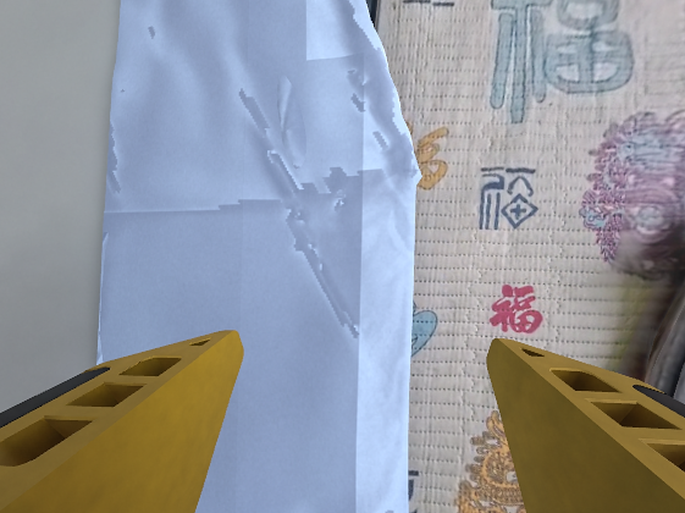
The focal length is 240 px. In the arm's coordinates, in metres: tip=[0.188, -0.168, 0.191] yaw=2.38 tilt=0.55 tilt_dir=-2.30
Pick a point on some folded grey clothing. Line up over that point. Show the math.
Folded grey clothing: at (672, 349)
Going straight down, the gripper lands at: (367, 305)
Offset right in the picture ≈ 0.236 m
Offset up in the picture ≈ -0.028 m
Picture right, in the arm's axes = (cos(yaw), sin(yaw)) = (cos(2.38), sin(2.38)) = (-0.724, 0.690)
Picture up, in the arm's axes = (-sin(yaw), cos(yaw)) = (-0.690, -0.724)
Move = offset right × picture right + offset up × picture up = 0.236 × (-0.724, 0.690) + (-0.028) × (-0.690, -0.724) = (-0.152, 0.183) m
Target = tip + move = (0.188, -0.168) + (-0.152, 0.183) = (0.036, 0.015) m
Distance to move = √((-0.152)² + 0.183²) = 0.238 m
Lined up to begin with (within 0.02 m)? 0.238 ≥ 0.02, so no
